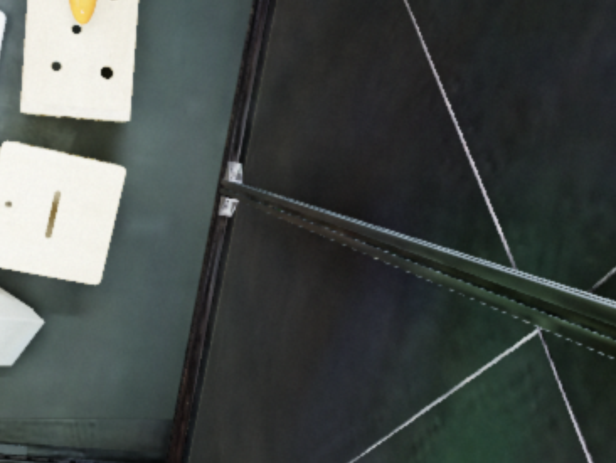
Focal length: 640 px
line length the surface at x=140, y=376 to the wooden drawer box located at x=24, y=221:
31 cm
range to the wooden drawer box located at x=24, y=221:
74 cm
more remote of the surface at x=184, y=443 and the surface at x=544, y=224:
the surface at x=184, y=443
